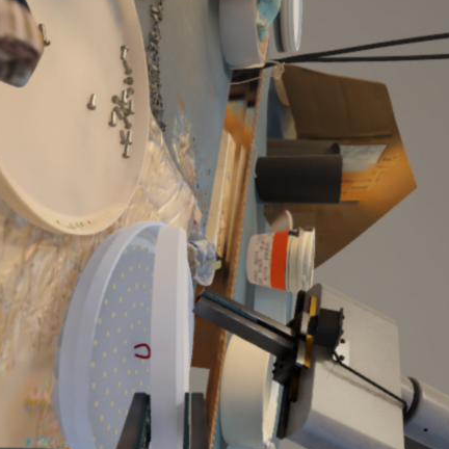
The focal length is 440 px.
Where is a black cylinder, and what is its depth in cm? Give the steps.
Position in the image: (276, 184)
Edges: (254, 179), (341, 179)
Size in pixels = 341 - 254 = 87 px
Actual size ≈ 15.0 cm
Depth = focal length × actual size / size in pixels = 440 × 15.0 / 87 = 75.9 cm
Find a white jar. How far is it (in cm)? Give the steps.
Position in the image: (281, 267)
Edges: (271, 287), (275, 231)
Size in pixels = √((275 - 271)² + (287 - 231)²) = 56 px
Actual size ≈ 9.9 cm
Depth = focal length × actual size / size in pixels = 440 × 9.9 / 56 = 77.8 cm
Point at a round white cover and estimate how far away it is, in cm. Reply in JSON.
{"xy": [163, 378], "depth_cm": 20.4}
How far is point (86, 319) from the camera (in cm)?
22.4
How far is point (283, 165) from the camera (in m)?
0.786
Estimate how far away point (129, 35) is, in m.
0.281
